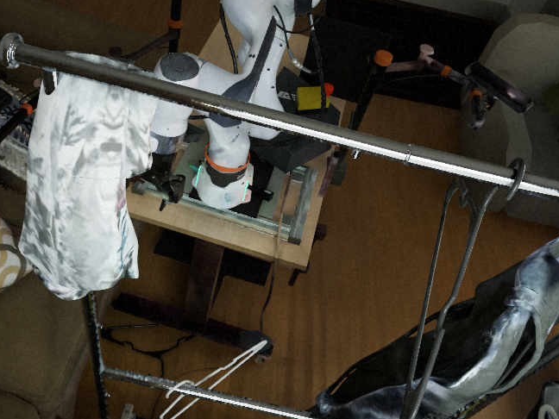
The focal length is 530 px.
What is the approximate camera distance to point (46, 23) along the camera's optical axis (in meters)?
2.056

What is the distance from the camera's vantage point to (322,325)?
89.34 inches

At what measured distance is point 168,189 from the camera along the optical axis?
3.594 feet

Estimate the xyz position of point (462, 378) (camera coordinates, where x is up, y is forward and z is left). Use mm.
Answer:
(-201, 646, -217)

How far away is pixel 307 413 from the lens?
1.138 metres

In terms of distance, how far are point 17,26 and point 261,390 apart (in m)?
1.735

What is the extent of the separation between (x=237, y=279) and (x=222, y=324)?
29.0cm

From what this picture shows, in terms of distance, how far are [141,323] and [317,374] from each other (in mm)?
726

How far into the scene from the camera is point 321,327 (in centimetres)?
226.3

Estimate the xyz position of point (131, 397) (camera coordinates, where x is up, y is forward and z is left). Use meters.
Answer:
(-0.680, 1.920, 0.536)

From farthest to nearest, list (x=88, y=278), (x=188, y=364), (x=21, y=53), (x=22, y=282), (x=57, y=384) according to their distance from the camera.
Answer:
(x=188, y=364)
(x=22, y=282)
(x=57, y=384)
(x=88, y=278)
(x=21, y=53)

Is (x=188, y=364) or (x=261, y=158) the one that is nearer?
(x=261, y=158)

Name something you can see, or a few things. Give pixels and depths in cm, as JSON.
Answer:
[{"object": "clothes hanger", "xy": [409, 415], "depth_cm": 54.9}]

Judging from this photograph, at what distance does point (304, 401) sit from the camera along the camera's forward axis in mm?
2049

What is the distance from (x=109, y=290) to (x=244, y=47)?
46.74 inches

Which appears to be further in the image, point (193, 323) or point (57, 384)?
point (193, 323)

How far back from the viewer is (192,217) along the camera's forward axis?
1570mm

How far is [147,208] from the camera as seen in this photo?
155.6 centimetres
